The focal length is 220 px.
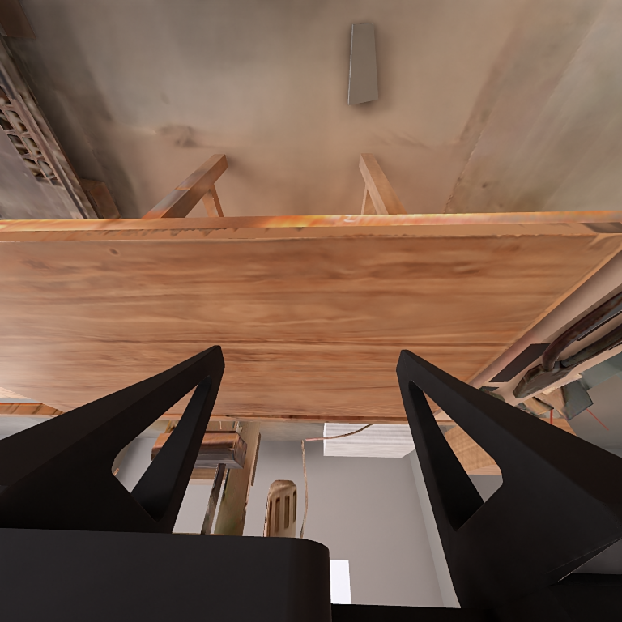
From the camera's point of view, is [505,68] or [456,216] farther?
[505,68]

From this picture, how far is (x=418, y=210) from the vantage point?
933 mm

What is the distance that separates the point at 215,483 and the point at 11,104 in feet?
3.581

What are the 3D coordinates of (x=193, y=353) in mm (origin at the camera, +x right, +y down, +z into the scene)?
(-125, 45, 239)

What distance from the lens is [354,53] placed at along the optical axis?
1.953 feet

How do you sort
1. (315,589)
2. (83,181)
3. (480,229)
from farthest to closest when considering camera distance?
(83,181) → (480,229) → (315,589)

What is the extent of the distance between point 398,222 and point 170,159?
3.298 ft

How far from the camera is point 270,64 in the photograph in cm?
63.7

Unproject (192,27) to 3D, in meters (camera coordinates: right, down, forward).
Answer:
(-0.313, -0.746, 0.592)

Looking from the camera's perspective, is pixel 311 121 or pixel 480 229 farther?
pixel 311 121

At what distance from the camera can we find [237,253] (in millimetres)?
145

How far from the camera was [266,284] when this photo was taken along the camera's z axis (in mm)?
164

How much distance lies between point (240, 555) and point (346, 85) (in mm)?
953

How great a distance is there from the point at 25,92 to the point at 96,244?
0.958m

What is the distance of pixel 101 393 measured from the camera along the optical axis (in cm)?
32.8

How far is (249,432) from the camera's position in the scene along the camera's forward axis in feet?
1.437

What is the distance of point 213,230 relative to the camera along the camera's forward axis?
0.474 feet
